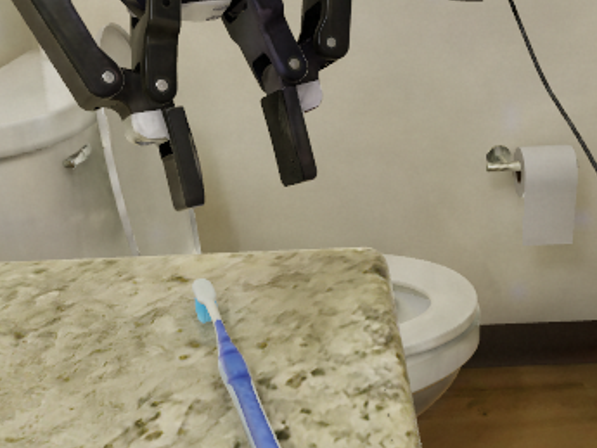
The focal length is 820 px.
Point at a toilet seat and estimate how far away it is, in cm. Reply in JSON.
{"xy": [438, 331], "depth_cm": 116.3}
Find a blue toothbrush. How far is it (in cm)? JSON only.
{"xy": [250, 417], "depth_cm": 32.9}
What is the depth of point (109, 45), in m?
1.16
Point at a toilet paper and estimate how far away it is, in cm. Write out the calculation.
Position in the image: (545, 168)
Endpoints: (545, 145), (545, 245)
Size in the image = 245 - 145 = 100 px
True size ≈ 19.6 cm
Depth = focal length * true size / size in the image = 820 * 19.6 / 100 = 160.7 cm
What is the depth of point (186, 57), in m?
1.59
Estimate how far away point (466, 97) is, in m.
1.61
